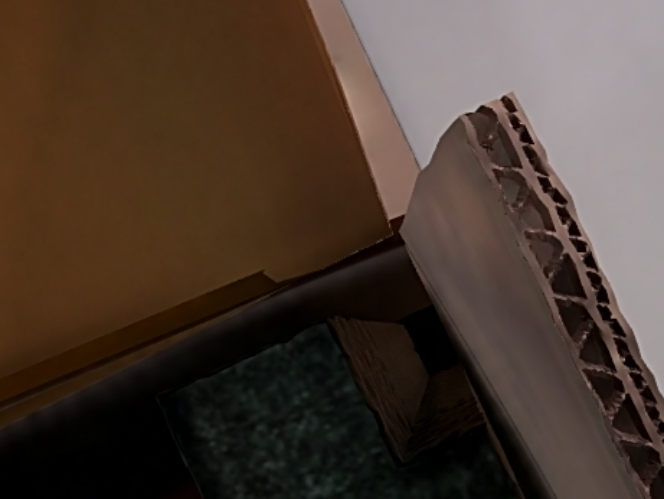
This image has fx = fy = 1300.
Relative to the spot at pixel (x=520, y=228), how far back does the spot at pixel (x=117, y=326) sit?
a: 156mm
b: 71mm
a
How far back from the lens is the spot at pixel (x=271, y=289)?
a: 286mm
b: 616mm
a
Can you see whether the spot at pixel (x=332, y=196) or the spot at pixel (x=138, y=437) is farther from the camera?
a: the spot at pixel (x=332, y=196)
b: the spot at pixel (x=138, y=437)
b
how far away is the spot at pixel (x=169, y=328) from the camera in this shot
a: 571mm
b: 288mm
b
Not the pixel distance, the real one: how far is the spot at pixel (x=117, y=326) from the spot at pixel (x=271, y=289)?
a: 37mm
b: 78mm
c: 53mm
a
